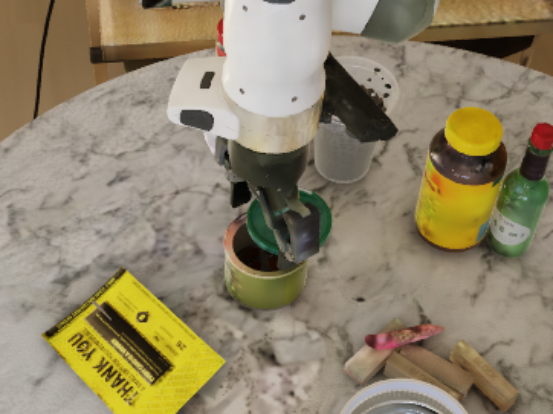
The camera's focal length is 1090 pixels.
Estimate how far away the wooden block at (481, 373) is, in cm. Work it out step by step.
True size ≈ 7.8 cm
Edge pixels: (453, 346), (513, 403)
Size in pixels = √((513 − 453)² + (403 − 346)²) = 83 px
Distance = focal length × true size / size in pixels = 1090 × 7.8 / 83 = 102.4 cm
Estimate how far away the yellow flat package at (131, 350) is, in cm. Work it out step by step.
True size ≈ 10.4 cm
Edge pixels: (91, 390), (171, 311)
Size in pixels = √((171 − 91)² + (390 − 311)²) = 112 px
Distance = focal length × true size / size in pixels = 1090 × 10.4 / 112 = 101.2 cm
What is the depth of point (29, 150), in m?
1.218
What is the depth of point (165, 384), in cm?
102.9
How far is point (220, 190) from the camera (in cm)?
120.6
